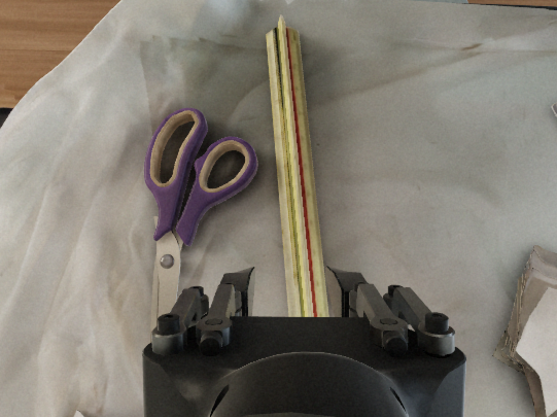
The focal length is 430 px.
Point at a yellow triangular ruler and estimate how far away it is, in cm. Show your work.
Pixel: (282, 56)
Edges: (276, 168), (312, 164)
Apparent size = sqrt((312 - 276)**2 + (168 - 164)**2) = 36 px
Actual size ~ 2.5 cm
Depth = focal length * actual size / apparent size = 430 * 2.5 / 36 = 29.9 cm
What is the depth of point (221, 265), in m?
0.29
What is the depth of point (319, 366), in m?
0.09
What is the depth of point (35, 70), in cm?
119.9
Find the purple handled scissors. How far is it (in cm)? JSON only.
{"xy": [163, 279], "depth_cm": 28.2}
